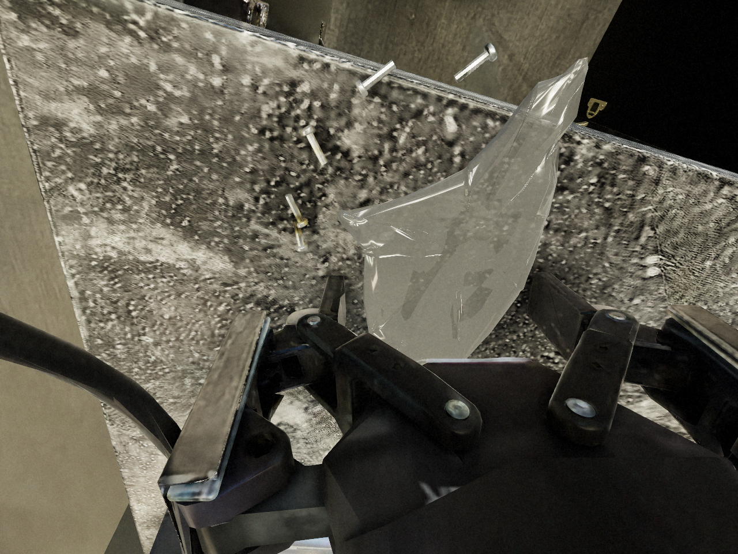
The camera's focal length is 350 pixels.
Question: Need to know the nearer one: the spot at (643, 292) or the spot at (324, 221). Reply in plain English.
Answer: The spot at (324, 221) is the nearer one.

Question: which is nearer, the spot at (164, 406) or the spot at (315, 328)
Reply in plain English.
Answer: Should be the spot at (315, 328).

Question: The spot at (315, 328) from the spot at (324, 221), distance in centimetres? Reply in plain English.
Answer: 5.0 cm

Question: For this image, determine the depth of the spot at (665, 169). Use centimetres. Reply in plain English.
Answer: 13.3 cm, roughly.

